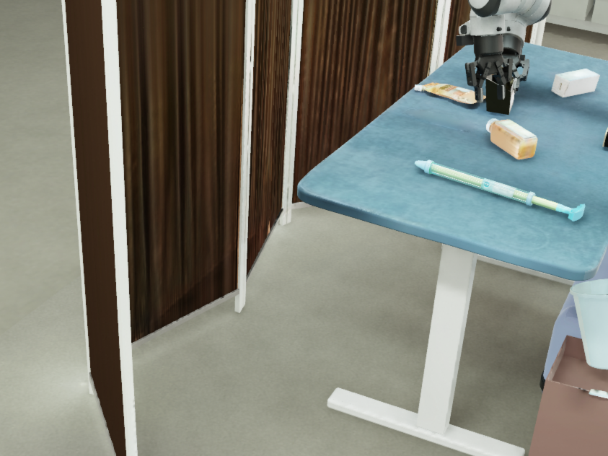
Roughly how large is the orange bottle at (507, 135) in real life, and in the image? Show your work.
Real size: about 14.2 cm
Edges: (490, 124), (535, 152)
Size in pixels = sqrt((535 - 490)^2 + (152 - 124)^2) = 53 px
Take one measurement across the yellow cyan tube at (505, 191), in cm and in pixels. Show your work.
Real size: about 41.8 cm
Edges: (418, 166), (583, 214)
Size in pixels = sqrt((583 - 418)^2 + (214 - 166)^2) = 172 px
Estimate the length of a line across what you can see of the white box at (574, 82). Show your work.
Real size: about 15.0 cm
Edges: (551, 87), (599, 78)
Size in pixels = sqrt((599 - 551)^2 + (87 - 78)^2) = 49 px
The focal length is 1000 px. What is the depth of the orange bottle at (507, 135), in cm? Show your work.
Depth = focal length * real size / size in pixels = 1000 * 14.2 / 53 = 267.9 cm
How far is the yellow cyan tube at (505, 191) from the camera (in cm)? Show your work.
Depth = focal length * real size / size in pixels = 1000 * 41.8 / 172 = 243.0 cm
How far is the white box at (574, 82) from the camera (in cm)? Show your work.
Depth = focal length * real size / size in pixels = 1000 * 15.0 / 49 = 306.1 cm
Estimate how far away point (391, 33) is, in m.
3.466
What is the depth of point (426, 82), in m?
2.964
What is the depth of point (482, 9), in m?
2.400
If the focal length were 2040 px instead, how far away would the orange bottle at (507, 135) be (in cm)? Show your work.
Depth = focal length * real size / size in pixels = 2040 * 14.2 / 53 = 546.6 cm
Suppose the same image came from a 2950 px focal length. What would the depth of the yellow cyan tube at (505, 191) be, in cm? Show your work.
Depth = focal length * real size / size in pixels = 2950 * 41.8 / 172 = 716.9 cm
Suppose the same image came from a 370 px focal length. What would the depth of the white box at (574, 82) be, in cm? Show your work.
Depth = focal length * real size / size in pixels = 370 * 15.0 / 49 = 113.3 cm
